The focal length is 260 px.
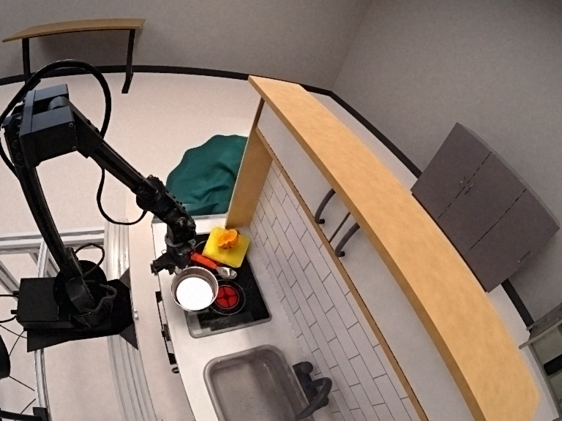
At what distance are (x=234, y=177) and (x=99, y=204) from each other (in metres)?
1.315

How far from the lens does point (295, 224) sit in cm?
52.2

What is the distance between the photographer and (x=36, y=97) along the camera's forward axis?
0.152 meters

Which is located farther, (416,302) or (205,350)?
(205,350)

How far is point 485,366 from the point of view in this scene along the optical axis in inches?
5.43

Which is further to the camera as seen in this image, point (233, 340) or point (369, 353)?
point (233, 340)

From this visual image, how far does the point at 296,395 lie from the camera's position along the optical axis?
0.442 metres

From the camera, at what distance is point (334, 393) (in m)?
0.423

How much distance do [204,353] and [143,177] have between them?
37.0cm

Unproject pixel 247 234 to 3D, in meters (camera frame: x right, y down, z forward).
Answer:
(-0.093, 0.067, 0.722)

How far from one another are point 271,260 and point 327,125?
38.1 centimetres

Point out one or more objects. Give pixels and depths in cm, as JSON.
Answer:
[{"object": "spoon", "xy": [227, 271], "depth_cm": 61.0}, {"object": "orange halved toy", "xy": [227, 242], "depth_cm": 62.3}, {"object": "silver pot", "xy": [202, 289], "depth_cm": 50.6}]

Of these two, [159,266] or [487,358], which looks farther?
[159,266]

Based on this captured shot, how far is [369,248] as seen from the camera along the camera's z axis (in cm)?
26.6

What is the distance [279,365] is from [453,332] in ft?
1.438

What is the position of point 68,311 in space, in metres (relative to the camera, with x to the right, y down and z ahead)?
(-0.329, 0.157, 0.284)

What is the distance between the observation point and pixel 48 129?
13.3 cm

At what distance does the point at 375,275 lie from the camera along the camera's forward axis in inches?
10.23
